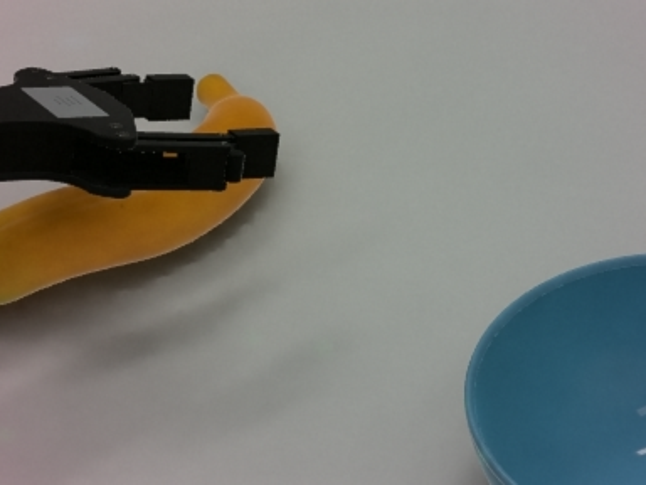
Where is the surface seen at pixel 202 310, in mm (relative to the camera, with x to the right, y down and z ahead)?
(-50, 28, 775)

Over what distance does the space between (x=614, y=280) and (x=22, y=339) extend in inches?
9.71

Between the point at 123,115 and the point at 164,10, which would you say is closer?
the point at 123,115

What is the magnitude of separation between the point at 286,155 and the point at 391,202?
2.44 inches

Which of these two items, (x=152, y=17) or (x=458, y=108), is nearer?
(x=458, y=108)

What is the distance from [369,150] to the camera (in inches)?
33.77

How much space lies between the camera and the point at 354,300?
77.3 centimetres

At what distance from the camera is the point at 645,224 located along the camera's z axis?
0.800 metres

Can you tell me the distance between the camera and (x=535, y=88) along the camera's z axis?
2.917 feet

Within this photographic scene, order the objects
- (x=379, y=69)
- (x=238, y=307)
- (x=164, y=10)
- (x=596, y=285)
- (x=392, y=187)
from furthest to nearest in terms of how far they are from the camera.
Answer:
(x=164, y=10), (x=379, y=69), (x=392, y=187), (x=238, y=307), (x=596, y=285)

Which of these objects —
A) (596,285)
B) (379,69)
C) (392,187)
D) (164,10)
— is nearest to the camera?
(596,285)

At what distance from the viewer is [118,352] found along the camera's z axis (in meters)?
0.757

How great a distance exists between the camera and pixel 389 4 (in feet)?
3.150

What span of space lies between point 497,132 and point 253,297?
0.509ft

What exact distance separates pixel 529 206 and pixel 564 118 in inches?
2.74

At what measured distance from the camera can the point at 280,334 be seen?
2.492 ft

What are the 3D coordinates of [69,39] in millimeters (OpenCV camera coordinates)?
(-129, -103, 955)

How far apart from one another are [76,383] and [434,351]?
14.3cm

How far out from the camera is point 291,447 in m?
0.707

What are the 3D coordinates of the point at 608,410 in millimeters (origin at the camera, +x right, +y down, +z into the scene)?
(104, 61, 684)

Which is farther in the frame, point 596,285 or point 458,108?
point 458,108

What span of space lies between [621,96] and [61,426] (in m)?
0.318

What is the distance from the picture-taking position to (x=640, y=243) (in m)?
0.790
